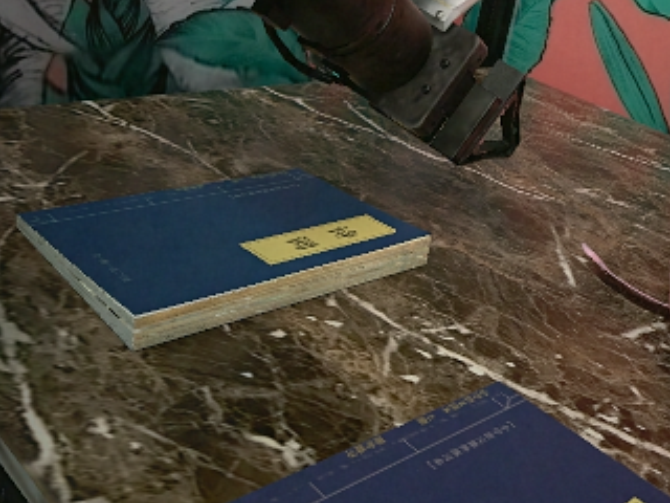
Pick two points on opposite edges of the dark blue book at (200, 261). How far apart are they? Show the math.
Actual span: about 19.2 cm
Edges: (69, 283), (416, 227)
Apparent span = sqrt((416 - 69)^2 + (283 - 227)^2) = 351 px
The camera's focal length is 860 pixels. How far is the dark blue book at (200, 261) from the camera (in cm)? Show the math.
Depth = focal length * actual span / apparent span = 860 * 19.2 / 351 = 47.0 cm
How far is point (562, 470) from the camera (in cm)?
35.4
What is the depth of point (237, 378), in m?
0.383
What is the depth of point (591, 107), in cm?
93.6
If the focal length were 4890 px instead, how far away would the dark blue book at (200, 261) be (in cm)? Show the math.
Depth = focal length * actual span / apparent span = 4890 * 19.2 / 351 = 267.5 cm
